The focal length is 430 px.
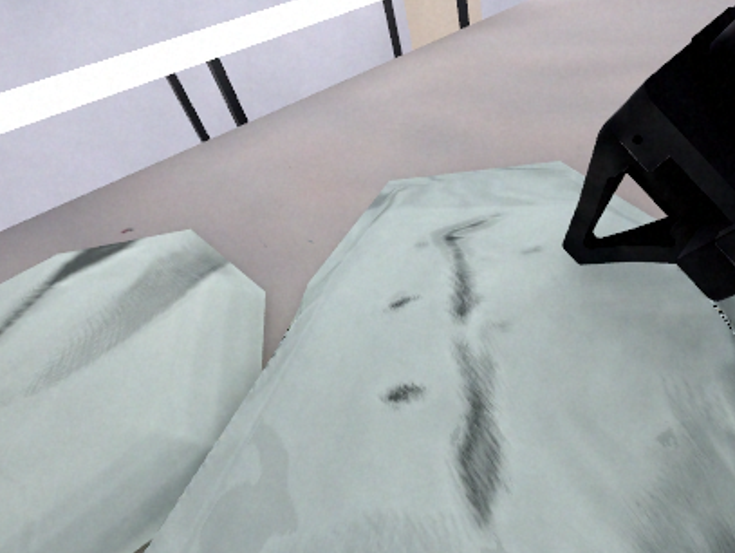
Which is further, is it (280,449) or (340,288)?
(340,288)

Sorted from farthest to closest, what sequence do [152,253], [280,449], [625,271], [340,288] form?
1. [152,253]
2. [340,288]
3. [625,271]
4. [280,449]

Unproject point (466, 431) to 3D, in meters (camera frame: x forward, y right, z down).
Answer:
(0.145, 0.036, 0.056)

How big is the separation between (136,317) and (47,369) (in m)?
0.063

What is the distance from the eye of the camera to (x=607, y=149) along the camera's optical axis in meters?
0.148

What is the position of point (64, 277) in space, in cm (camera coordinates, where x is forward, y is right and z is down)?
(51.9, -31.6, 0.7)

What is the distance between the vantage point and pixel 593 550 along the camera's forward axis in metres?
0.095

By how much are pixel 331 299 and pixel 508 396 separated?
0.524ft

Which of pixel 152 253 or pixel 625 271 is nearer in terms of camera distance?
pixel 625 271

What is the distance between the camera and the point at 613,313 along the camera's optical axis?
0.187 m

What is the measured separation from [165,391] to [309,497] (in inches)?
6.69

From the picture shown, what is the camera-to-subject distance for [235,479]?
171 mm

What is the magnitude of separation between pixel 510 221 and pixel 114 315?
308 mm

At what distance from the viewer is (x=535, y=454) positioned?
0.422 feet

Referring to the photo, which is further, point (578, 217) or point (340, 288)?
point (340, 288)

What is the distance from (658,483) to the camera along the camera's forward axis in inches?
4.22

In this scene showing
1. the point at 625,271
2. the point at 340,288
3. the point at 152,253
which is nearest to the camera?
the point at 625,271

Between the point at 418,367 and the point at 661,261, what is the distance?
0.113m

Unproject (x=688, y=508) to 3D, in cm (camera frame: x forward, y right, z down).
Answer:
(9.7, 8.7, 6.3)

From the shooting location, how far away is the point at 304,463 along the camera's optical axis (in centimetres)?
16.1

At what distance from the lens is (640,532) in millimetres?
96

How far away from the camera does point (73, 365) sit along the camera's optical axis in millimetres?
322
